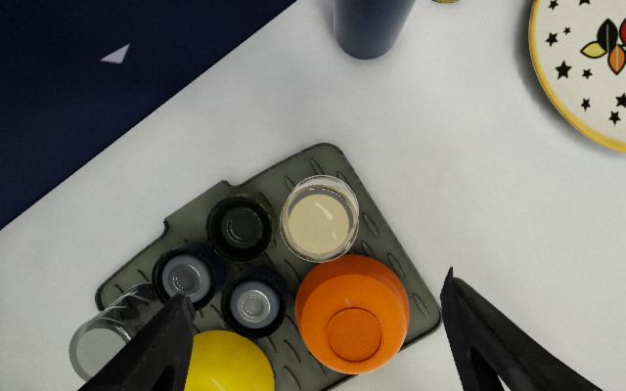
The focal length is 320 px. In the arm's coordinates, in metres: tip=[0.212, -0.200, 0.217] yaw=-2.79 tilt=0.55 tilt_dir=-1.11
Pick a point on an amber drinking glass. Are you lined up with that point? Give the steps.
Amber drinking glass: pixel (324, 226)
Where the gripper would land: (327, 220)
Offset right in the image ~ -0.003 m
Offset up in the image ~ -0.005 m
Image right, in the arm's axes = (cos(yaw), sin(yaw)) = (cos(-2.79), sin(-2.79)) = (-0.939, -0.344)
Image up, in the arm's axes = (-sin(yaw), cos(yaw)) = (0.344, -0.939)
Move = offset right * image right + offset up * image up = -0.003 * (-0.939, -0.344) + (-0.005) * (0.344, -0.939) = (0.001, 0.006) m
New position = tip + move = (0.212, -0.200) + (0.001, 0.006) = (0.213, -0.194) m
Distance to move = sqrt(0.001**2 + 0.006**2) = 0.006 m
Lined up (within 0.02 m)? 0.006 < 0.02, so yes
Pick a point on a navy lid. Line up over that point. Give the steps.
Navy lid: pixel (251, 287)
Where the gripper would land: (327, 220)
Offset right in the image ~ -0.077 m
Offset up in the image ~ -0.072 m
Image right, in the arm's axes = (cos(yaw), sin(yaw)) = (cos(-2.79), sin(-2.79)) = (-0.939, -0.344)
Image up, in the arm's axes = (-sin(yaw), cos(yaw)) = (0.344, -0.939)
Move = offset right * image right + offset up * image up = -0.077 * (-0.939, -0.344) + (-0.072) * (0.344, -0.939) = (0.048, 0.094) m
New position = tip + move = (0.212, -0.200) + (0.048, 0.094) = (0.260, -0.106) m
Distance to move = sqrt(0.048**2 + 0.094**2) = 0.106 m
Lined up before moving (within 0.02 m)? 0.106 >= 0.02, so no
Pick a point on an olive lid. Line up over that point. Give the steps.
Olive lid: pixel (230, 220)
Where the gripper would land: (327, 220)
Offset right in the image ~ -0.097 m
Offset up in the image ~ -0.006 m
Image right, in the arm's axes = (cos(yaw), sin(yaw)) = (cos(-2.79), sin(-2.79)) = (-0.939, -0.344)
Image up, in the arm's axes = (-sin(yaw), cos(yaw)) = (0.344, -0.939)
Move = offset right * image right + offset up * image up = -0.097 * (-0.939, -0.344) + (-0.006) * (0.344, -0.939) = (0.089, 0.039) m
New position = tip + move = (0.212, -0.200) + (0.089, 0.039) = (0.301, -0.161) m
Distance to move = sqrt(0.089**2 + 0.039**2) = 0.097 m
Lined up before moving (within 0.02 m)? 0.097 >= 0.02, so no
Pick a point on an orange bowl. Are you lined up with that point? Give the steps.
Orange bowl: pixel (347, 313)
Where the gripper would land: (327, 220)
Offset right in the image ~ 0.014 m
Offset up in the image ~ -0.087 m
Image right, in the arm's axes = (cos(yaw), sin(yaw)) = (cos(-2.79), sin(-2.79)) = (-0.939, -0.344)
Image up, in the arm's axes = (-sin(yaw), cos(yaw)) = (0.344, -0.939)
Move = offset right * image right + offset up * image up = 0.014 * (-0.939, -0.344) + (-0.087) * (0.344, -0.939) = (-0.043, 0.077) m
New position = tip + move = (0.212, -0.200) + (-0.043, 0.077) = (0.169, -0.123) m
Distance to move = sqrt((-0.043)**2 + 0.077**2) = 0.088 m
Lined up (within 0.02 m)? 0.088 >= 0.02, so no
